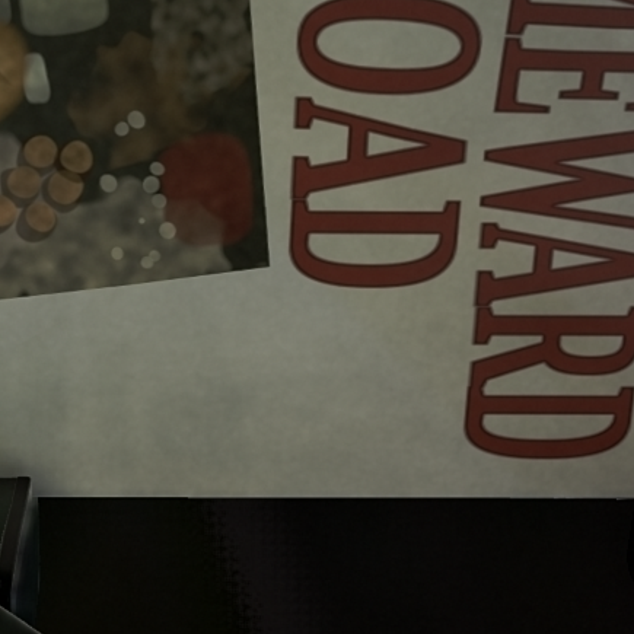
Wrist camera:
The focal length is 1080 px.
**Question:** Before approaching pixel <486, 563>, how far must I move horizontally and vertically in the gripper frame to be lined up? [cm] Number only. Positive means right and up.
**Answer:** (3.5, -2.6)

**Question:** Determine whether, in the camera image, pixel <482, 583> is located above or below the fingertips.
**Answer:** below

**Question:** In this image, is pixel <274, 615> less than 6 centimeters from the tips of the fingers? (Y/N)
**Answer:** Y

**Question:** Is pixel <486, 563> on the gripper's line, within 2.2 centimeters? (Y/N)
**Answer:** N

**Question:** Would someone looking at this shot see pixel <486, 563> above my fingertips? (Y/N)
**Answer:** N

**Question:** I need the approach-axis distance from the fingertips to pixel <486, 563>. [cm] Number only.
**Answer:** 2.1

